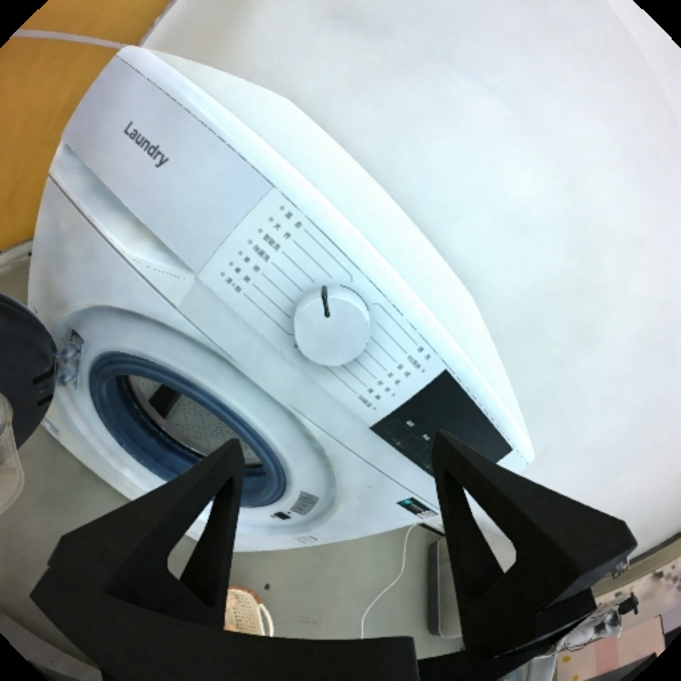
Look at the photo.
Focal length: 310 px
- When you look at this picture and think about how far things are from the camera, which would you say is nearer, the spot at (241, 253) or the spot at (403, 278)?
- Looks like the spot at (241, 253).
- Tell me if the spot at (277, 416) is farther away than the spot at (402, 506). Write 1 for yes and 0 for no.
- 0
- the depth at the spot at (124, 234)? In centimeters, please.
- The spot at (124, 234) sits about 20.6 cm away.
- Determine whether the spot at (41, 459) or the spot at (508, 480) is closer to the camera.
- Should be the spot at (508, 480).
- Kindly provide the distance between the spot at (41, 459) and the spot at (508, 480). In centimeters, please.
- That's roughly 92.3 cm.
